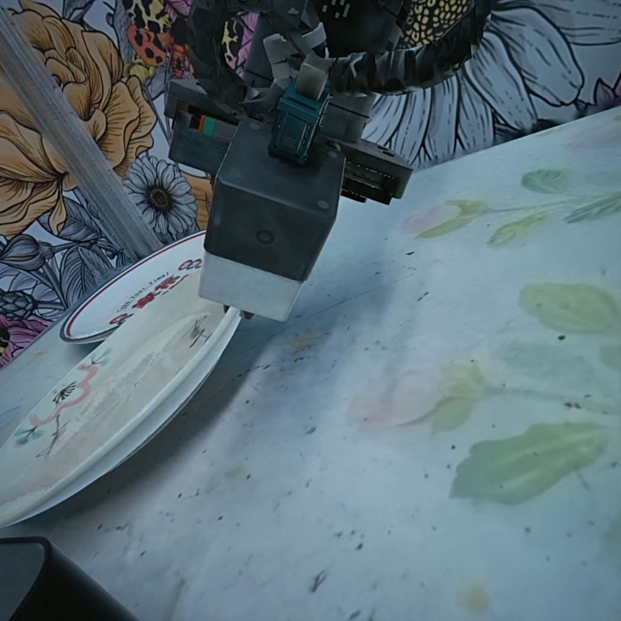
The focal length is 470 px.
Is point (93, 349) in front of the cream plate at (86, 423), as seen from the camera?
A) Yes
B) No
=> B
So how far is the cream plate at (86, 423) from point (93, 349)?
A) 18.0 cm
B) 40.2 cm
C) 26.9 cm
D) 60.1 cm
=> A
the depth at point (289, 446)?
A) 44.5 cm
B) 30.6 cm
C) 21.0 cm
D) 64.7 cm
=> C
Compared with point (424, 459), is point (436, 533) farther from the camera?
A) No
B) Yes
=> A
